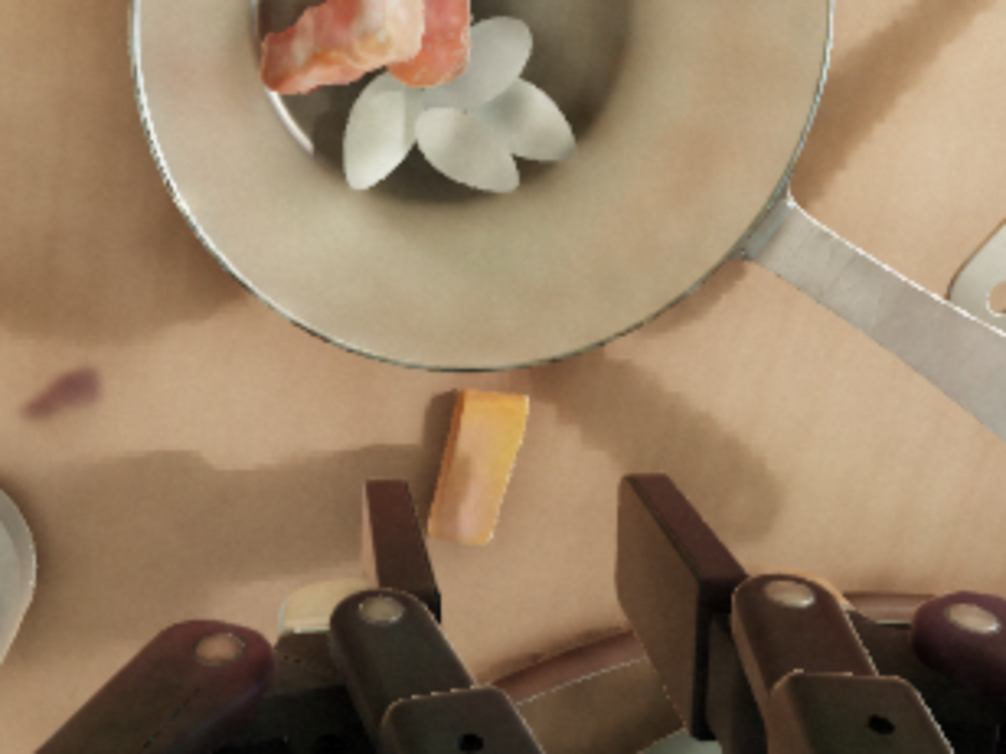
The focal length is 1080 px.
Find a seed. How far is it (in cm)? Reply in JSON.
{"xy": [501, 60], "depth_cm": 16.3}
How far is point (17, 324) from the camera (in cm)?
17.8
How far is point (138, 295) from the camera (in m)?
0.178
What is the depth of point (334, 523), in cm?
19.4
